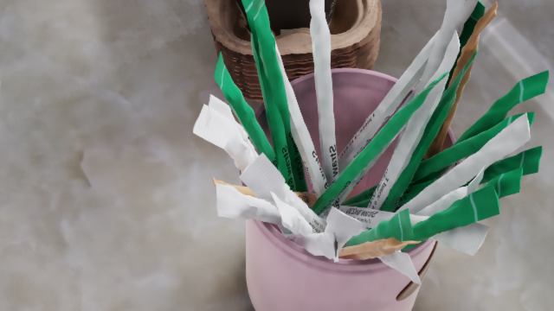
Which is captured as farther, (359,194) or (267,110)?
(359,194)

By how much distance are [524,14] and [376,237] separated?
34.1 centimetres

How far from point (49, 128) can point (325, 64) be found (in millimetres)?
248

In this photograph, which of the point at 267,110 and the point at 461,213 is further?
the point at 267,110

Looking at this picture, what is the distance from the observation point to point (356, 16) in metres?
0.554

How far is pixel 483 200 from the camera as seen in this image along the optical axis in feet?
1.148

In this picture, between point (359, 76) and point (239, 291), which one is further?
point (239, 291)

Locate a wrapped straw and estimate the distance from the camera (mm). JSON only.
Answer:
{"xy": [318, 25], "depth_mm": 429}

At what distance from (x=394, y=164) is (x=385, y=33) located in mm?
233

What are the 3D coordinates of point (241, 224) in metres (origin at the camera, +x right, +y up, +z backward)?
(-0.023, -0.044, -0.582)

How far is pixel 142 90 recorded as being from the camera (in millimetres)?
628

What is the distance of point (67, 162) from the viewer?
602 mm

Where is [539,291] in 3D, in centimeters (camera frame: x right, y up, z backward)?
(16.1, -8.4, -56.2)

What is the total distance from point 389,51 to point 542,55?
107mm

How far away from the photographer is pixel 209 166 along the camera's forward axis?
60.1 cm

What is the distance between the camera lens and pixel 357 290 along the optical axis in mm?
441

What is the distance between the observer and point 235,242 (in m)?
0.576

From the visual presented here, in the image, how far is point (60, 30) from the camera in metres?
0.650
